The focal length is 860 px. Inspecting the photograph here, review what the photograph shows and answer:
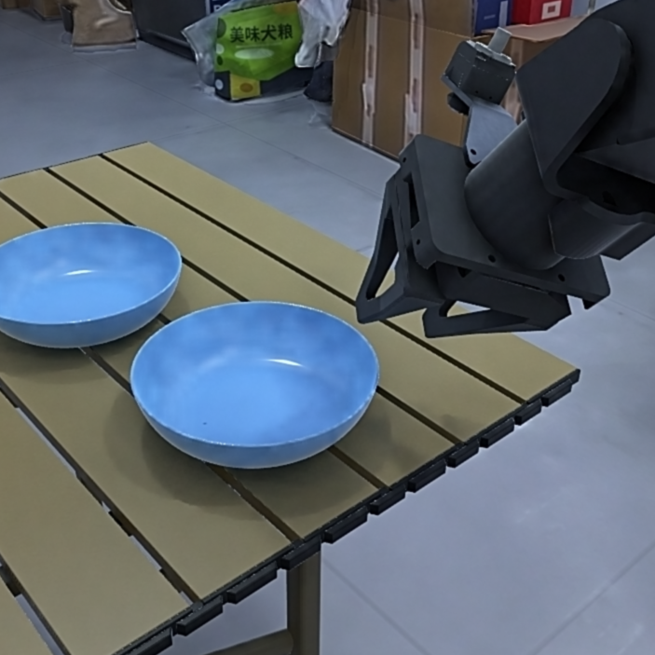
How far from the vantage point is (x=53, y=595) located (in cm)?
37.7

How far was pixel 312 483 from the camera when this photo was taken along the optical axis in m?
0.437

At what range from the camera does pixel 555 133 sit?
318mm

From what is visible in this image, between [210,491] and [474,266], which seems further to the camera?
[210,491]

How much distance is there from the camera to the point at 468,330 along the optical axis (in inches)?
17.32

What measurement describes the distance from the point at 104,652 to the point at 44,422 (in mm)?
158

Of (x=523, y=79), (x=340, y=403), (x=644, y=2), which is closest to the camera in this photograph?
(x=644, y=2)

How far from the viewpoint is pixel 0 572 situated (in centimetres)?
39.8

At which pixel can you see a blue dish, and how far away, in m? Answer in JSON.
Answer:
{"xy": [306, 375], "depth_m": 0.509}

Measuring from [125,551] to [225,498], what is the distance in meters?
0.054

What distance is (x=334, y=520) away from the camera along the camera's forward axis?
416 mm

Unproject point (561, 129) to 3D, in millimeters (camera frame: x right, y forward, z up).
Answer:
(87, 316, 73)

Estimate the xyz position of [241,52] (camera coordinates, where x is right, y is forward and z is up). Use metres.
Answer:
(-0.224, 2.223, 0.719)

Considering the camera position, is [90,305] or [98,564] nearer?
[98,564]

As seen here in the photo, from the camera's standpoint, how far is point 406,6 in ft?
5.979

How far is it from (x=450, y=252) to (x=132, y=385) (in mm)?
190

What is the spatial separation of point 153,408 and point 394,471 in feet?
0.438

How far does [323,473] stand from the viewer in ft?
1.454
